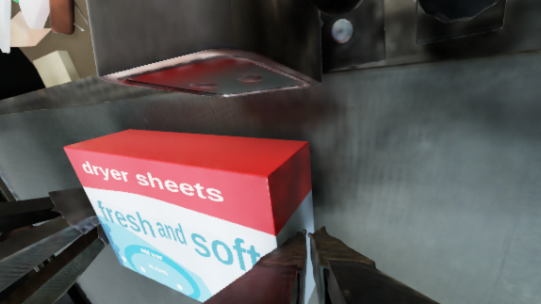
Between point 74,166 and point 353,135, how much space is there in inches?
5.55

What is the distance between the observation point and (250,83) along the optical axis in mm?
75

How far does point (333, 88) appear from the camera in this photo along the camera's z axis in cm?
8.4

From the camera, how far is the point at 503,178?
0.214ft

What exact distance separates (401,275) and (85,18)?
1.372ft

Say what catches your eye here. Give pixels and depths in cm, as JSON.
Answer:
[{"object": "small white block", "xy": [32, 8], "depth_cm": 34.3}, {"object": "reddish-brown block", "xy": [63, 18], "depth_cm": 32.4}]

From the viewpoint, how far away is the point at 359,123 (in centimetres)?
8.4

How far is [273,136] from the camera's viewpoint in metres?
0.11

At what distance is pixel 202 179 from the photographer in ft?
0.28

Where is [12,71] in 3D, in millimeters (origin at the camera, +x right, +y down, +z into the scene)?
(-488, -155, 526)

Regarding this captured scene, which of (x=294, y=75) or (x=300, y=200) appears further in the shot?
(x=300, y=200)

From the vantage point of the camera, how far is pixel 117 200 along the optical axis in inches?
4.92

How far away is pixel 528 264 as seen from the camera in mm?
69

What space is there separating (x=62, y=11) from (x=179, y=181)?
0.36 metres

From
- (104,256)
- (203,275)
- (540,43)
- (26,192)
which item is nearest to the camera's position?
(540,43)

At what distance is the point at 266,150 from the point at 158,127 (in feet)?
0.28

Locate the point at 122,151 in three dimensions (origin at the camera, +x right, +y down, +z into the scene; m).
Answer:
(-0.063, 0.000, 0.112)

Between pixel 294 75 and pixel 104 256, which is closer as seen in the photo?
pixel 294 75
